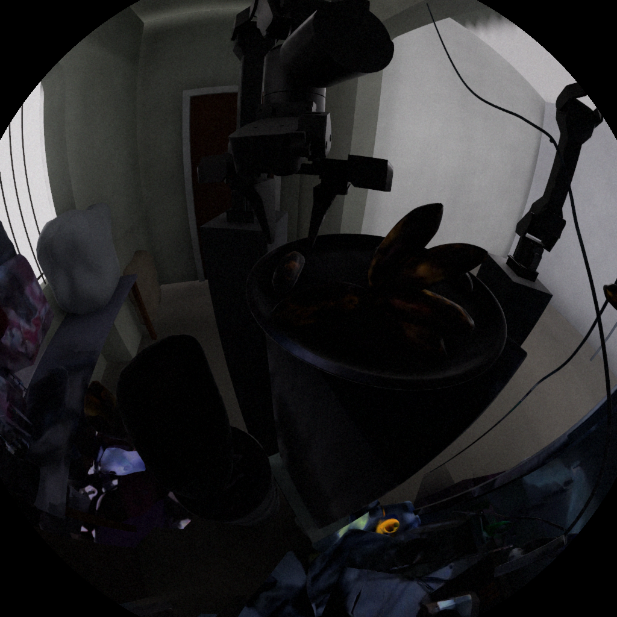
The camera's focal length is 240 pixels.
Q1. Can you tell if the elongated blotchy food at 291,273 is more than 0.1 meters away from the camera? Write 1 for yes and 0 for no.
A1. 1

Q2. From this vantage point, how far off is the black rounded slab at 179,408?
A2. 0.319 meters

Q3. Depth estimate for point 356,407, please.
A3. 0.172 meters

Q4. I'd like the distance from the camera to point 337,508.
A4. 0.279 meters

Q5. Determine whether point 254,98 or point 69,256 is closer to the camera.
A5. point 254,98

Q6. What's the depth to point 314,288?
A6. 0.196 meters

